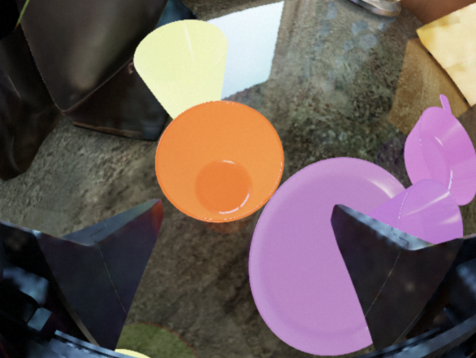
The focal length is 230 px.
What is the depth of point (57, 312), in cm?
4.1
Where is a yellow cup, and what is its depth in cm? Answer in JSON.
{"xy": [181, 56], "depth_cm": 20.8}
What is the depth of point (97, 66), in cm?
19.8
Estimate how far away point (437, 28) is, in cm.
24.6
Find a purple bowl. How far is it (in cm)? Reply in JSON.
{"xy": [432, 137], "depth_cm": 23.1}
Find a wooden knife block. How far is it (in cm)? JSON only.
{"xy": [457, 44], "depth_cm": 22.3}
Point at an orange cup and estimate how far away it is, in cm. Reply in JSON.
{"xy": [198, 169], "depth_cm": 20.8}
